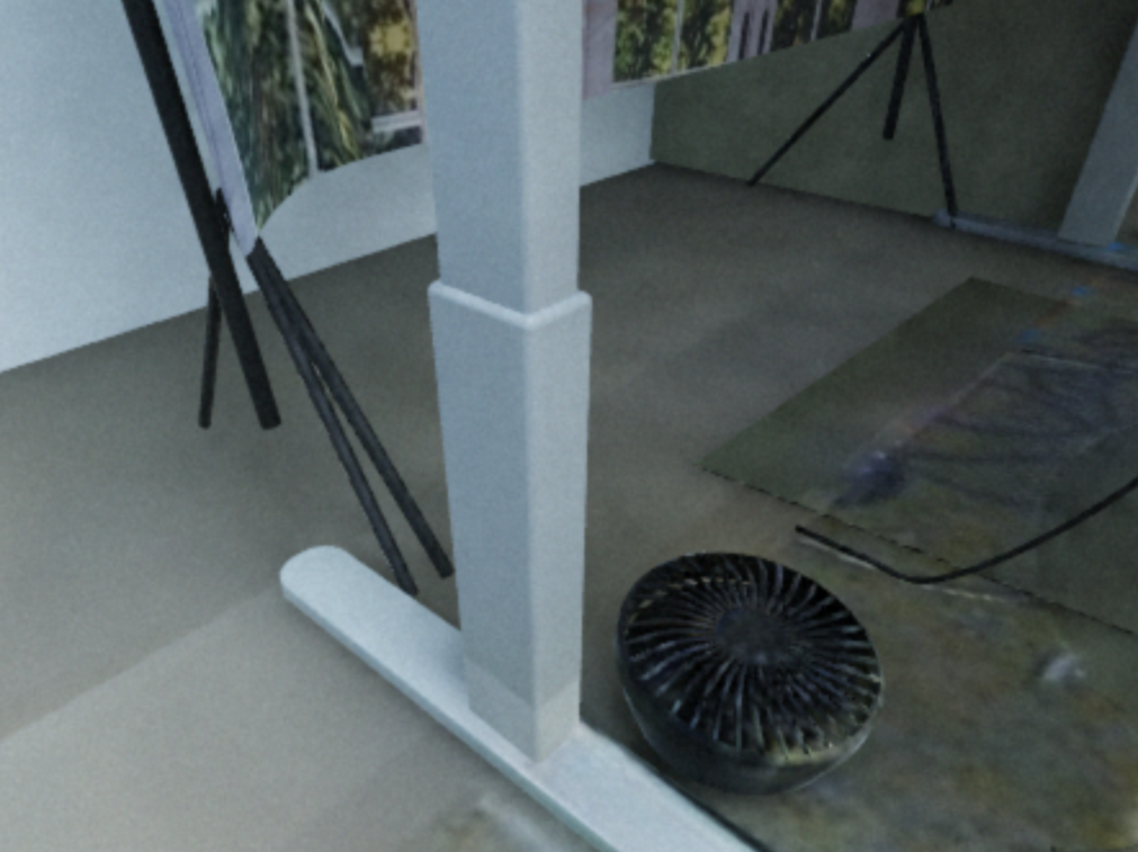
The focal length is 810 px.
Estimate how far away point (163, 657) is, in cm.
76.0
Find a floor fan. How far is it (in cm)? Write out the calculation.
Position in the image: (717, 688)
Edges: (690, 553), (805, 784)
Size in the image = √((805 - 690)² + (784 - 553)²) = 258 px
True size ≈ 21.0 cm
Depth = focal length × true size / size in the image = 810 × 21.0 / 258 = 65.9 cm
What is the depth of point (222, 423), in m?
1.104
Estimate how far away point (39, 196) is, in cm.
119.4
